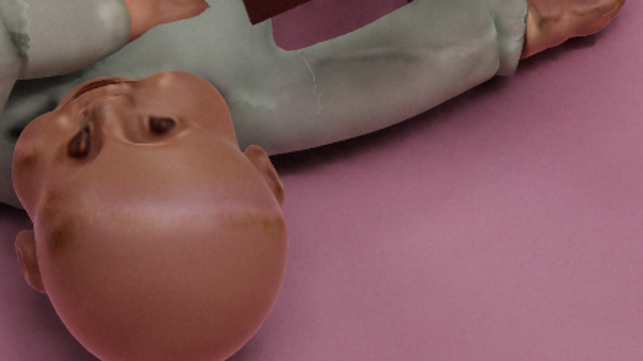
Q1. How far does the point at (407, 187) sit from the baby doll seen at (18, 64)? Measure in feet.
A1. About 0.7 feet.

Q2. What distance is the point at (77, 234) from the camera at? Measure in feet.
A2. About 7.0 feet.

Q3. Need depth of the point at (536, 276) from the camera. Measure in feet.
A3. About 7.4 feet.

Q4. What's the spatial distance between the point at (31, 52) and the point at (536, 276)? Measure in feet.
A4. About 0.8 feet.

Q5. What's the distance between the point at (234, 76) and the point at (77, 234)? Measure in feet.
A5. About 0.5 feet.

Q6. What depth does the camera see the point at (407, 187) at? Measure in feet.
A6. About 7.5 feet.

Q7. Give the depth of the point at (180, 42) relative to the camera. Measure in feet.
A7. About 7.4 feet.

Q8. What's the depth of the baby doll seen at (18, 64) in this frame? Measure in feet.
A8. About 7.2 feet.

